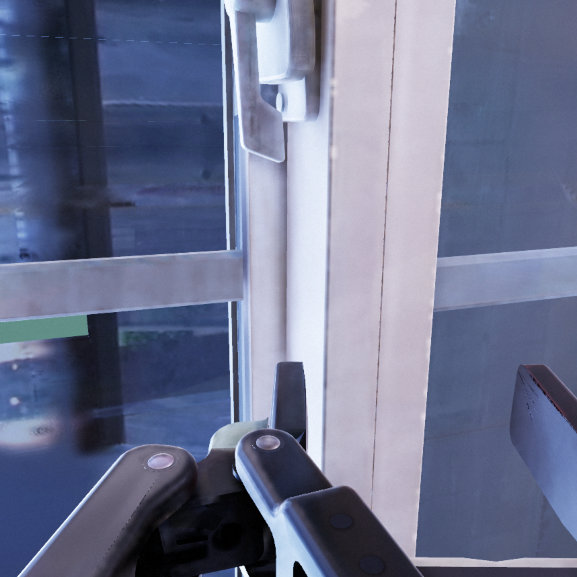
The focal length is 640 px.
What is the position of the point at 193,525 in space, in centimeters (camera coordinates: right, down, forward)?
(-1.6, 4.1, 10.9)

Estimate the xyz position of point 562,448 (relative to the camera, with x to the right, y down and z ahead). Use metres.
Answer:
(0.058, 0.034, 0.132)

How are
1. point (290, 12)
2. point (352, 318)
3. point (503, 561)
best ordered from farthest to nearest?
1. point (352, 318)
2. point (290, 12)
3. point (503, 561)

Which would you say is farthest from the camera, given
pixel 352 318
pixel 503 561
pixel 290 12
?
pixel 352 318

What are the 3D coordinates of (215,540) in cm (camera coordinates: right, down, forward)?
(-1.3, 4.4, 11.2)

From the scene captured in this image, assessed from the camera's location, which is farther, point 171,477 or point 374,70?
point 374,70

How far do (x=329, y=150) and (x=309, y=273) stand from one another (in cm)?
3.5

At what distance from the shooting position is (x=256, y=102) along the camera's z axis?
0.16 metres

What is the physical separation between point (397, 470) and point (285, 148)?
9.9cm

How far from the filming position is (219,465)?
0.12 metres

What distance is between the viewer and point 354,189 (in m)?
0.16

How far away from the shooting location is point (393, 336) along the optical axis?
17.2 centimetres

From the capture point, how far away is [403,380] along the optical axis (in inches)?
6.95

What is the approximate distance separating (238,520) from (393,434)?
0.259 ft

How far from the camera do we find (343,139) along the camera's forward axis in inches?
6.00

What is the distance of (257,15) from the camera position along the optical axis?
154mm

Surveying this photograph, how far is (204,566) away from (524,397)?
3.43 inches

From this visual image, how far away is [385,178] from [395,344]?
0.04 meters

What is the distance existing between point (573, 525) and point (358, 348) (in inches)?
2.59

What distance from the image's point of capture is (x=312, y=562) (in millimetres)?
83

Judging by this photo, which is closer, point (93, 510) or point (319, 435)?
point (93, 510)

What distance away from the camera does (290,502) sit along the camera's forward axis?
9.3 centimetres

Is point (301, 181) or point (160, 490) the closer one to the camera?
point (160, 490)
